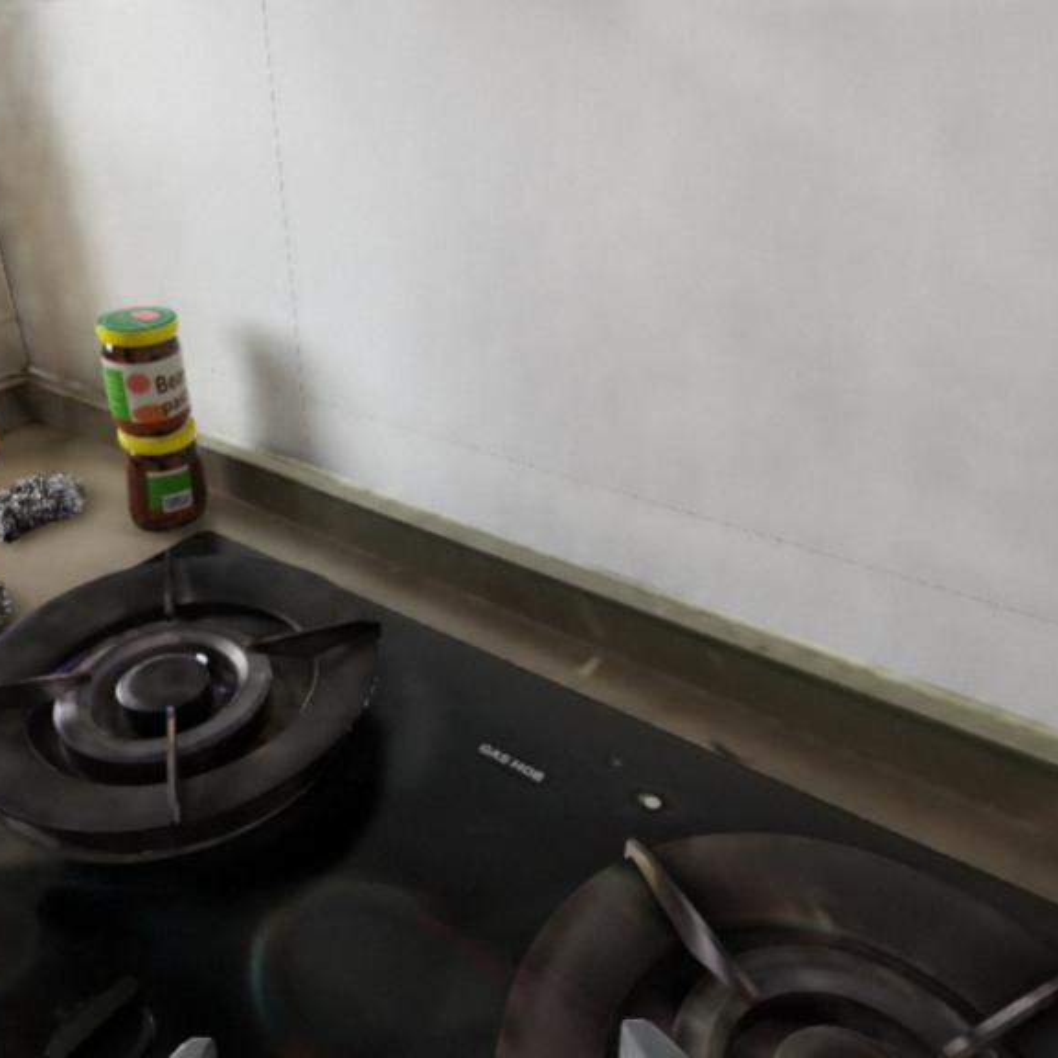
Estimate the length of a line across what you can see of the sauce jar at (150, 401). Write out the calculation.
Real size ~ 17.5 cm
Opposite edges: (138, 330), (172, 530)
Apparent size = sqrt((172 - 138)**2 + (530 - 330)**2) = 203 px
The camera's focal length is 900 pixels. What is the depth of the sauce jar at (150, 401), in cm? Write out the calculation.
Depth = focal length * real size / apparent size = 900 * 17.5 / 203 = 77.6 cm
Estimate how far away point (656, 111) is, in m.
0.473
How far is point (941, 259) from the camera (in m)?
0.421
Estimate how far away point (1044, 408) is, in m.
0.420
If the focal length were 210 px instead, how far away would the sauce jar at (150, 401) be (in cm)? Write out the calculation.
Depth = focal length * real size / apparent size = 210 * 17.5 / 203 = 18.1 cm
